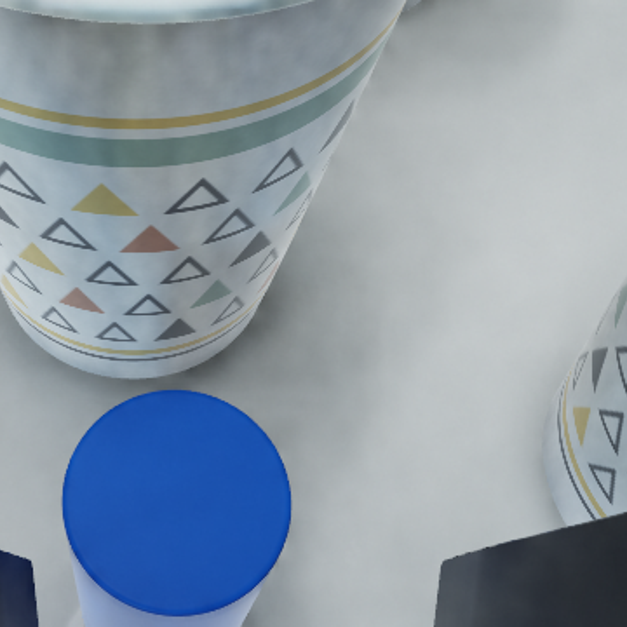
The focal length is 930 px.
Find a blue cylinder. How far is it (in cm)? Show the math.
Location: (213, 512)
Edge pixels: (62, 508), (290, 508)
Size in pixels = 290 - 62 = 228 px
Actual size ≈ 2.9 cm
Distance from the camera = focal length · actual size / size in pixels = 930 · 2.9 / 228 = 11.8 cm
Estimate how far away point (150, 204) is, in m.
0.126
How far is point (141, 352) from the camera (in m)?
0.177
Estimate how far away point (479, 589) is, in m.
0.093
